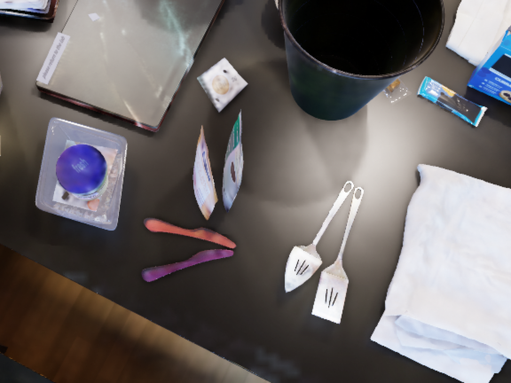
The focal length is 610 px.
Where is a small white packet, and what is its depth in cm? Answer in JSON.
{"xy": [222, 86], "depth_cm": 126.5}
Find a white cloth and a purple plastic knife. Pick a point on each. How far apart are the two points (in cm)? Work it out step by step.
White cloth: pixel (471, 227), depth ≈ 116.0 cm
Purple plastic knife: pixel (169, 268), depth ≈ 113.9 cm
Difference in the image plane ≈ 58.2 cm
Depth difference = 116.0 - 113.9 = 2.1 cm
Straight-line distance = √(difference in the image plane² + depth difference²) = √(58.2² + 2.1²) = 58.2 cm
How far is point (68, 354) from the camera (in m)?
1.82
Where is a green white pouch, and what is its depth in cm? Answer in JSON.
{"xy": [235, 180], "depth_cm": 106.1}
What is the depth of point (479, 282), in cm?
112.0
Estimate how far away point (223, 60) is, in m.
1.29
